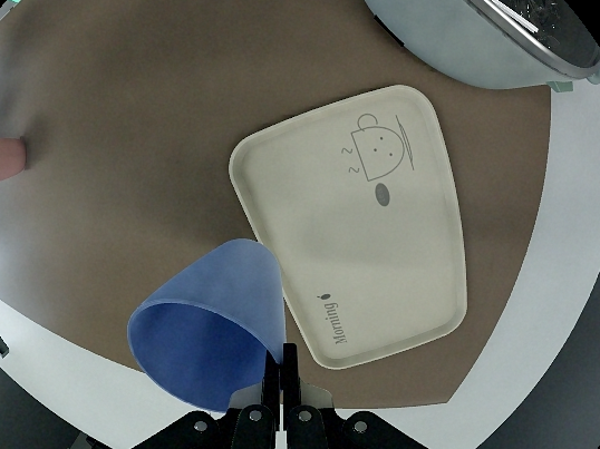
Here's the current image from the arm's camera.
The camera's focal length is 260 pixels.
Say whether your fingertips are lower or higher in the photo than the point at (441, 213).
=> Lower
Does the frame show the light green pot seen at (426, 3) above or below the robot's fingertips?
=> Above
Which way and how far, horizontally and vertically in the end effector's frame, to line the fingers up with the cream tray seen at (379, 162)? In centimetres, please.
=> Right by 9.4 centimetres, up by 9.1 centimetres
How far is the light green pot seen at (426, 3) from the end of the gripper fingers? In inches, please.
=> Around 9.5 inches
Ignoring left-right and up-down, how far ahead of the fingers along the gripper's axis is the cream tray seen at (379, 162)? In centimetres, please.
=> Around 15.1 centimetres
